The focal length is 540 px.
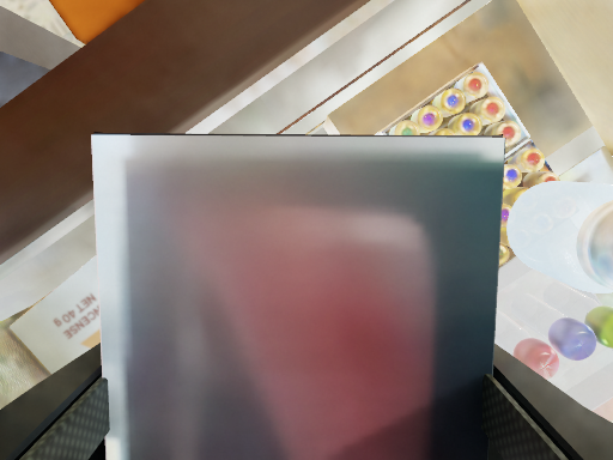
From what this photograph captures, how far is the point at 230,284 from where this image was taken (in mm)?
80

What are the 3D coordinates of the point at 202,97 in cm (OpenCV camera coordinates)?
(-3.0, -3.9, 15.9)

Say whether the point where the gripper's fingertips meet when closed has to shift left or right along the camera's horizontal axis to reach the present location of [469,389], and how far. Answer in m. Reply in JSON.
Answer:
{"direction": "right", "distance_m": 0.026}

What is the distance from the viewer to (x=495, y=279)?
0.08 m

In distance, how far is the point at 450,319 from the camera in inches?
3.17

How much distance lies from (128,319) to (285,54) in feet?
0.34

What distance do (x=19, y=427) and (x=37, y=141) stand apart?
114 millimetres

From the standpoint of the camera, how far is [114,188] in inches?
3.08

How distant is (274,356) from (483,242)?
0.115 ft

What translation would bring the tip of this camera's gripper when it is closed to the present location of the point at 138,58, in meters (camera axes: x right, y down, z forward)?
(-0.048, -0.076, 0.050)

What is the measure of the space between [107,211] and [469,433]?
0.06m

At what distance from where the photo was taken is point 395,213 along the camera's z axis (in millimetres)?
79

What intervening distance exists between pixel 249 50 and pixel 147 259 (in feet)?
0.32

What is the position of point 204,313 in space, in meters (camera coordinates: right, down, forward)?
(-0.015, 0.012, 0.081)

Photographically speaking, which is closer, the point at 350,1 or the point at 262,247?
the point at 262,247

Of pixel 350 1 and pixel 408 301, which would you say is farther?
pixel 350 1

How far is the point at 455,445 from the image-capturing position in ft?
0.27

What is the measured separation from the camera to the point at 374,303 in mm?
80

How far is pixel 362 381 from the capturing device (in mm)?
82

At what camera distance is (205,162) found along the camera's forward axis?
3.06 inches

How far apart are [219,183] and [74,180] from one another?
4.00 inches

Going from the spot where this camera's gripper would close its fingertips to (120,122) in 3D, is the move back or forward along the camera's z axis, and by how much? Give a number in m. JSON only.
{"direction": "forward", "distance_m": 0.053}

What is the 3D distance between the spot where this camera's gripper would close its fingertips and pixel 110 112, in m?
0.10

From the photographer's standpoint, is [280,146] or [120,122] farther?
[120,122]

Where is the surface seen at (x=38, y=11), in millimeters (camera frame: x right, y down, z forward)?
(-528, -431, 1072)
